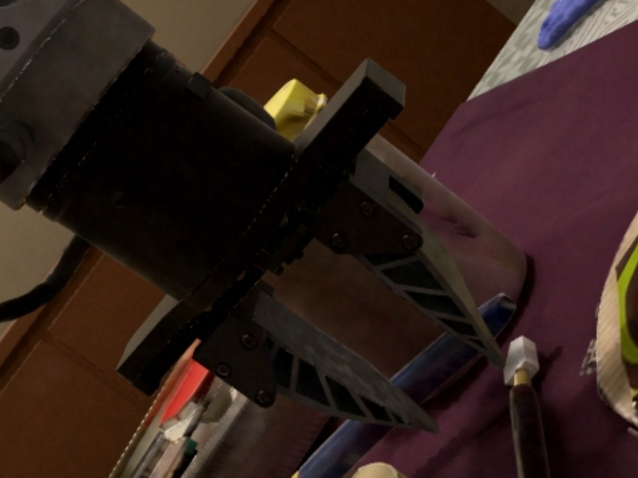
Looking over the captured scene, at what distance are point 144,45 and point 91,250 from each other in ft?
6.485

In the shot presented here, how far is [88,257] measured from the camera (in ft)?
7.521

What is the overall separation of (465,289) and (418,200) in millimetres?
35

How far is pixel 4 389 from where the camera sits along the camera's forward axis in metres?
2.199

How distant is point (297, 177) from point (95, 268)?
1.970m

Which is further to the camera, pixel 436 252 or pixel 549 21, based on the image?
pixel 549 21

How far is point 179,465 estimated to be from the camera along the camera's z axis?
1.959ft

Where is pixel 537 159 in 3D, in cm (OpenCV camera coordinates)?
(11.7, -4.3, 62.1)

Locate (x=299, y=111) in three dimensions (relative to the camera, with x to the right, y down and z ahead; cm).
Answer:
(-0.9, -5.4, 48.8)

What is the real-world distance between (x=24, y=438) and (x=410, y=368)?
1.876 meters

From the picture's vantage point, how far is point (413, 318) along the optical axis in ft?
1.613

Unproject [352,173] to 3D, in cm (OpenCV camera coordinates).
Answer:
(1.1, -2.1, 37.1)

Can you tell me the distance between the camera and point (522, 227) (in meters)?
0.572

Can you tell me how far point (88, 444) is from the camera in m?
2.238

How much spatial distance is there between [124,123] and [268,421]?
289mm

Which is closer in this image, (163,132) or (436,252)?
(163,132)

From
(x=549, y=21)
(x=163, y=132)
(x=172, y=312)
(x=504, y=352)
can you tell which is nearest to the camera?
(x=163, y=132)

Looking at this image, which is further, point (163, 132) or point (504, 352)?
point (504, 352)

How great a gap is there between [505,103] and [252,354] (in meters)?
0.407

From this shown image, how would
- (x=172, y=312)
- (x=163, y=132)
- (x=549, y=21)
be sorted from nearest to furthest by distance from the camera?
(x=163, y=132)
(x=172, y=312)
(x=549, y=21)

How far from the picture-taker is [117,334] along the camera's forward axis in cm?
227.9

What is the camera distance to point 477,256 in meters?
0.501

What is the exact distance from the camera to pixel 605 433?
1.249ft
